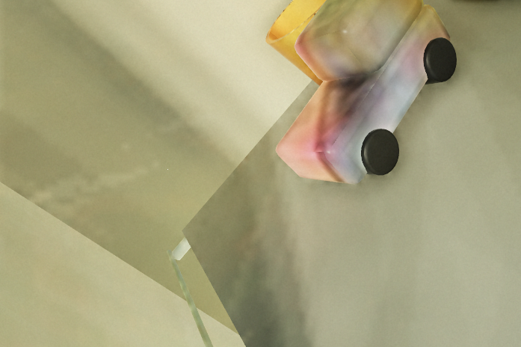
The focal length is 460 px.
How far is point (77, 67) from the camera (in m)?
0.197
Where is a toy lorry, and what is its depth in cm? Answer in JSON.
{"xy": [377, 73], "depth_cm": 13.8}
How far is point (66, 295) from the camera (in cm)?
15.1
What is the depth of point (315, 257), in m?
0.140
